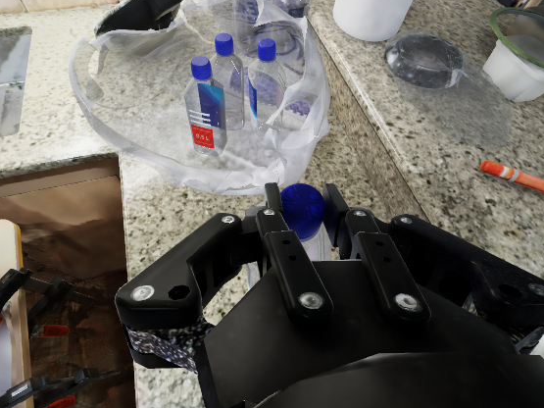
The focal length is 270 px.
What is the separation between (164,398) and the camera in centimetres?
35.7

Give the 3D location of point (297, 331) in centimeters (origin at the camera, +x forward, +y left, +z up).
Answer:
(6.9, -0.6, -3.3)

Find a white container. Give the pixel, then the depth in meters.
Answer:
(529, 83), 0.487 meters

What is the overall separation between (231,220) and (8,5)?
1.060m

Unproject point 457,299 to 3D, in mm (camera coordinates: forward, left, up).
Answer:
(107, -72, -38)

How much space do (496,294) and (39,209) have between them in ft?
2.859

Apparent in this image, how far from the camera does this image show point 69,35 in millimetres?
713

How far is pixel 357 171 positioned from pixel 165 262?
0.531 metres

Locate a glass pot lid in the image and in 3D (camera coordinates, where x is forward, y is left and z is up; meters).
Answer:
[524,26], at (0.499, -0.439, 0.306)

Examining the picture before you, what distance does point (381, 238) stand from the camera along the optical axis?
10.0 centimetres

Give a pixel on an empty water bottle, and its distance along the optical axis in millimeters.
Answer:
[210, 129], 488 millimeters

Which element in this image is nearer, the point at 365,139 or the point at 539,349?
the point at 539,349

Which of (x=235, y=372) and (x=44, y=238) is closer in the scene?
(x=235, y=372)

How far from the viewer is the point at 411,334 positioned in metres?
0.070

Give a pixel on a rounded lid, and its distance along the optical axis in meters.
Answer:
(420, 79), 0.487 meters

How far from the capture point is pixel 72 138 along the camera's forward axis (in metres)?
0.555

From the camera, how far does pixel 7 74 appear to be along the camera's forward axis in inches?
31.32

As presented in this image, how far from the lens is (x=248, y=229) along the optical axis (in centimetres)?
12.0

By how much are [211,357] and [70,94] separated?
29.96 inches

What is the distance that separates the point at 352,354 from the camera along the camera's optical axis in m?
0.064

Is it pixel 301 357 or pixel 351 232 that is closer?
pixel 301 357
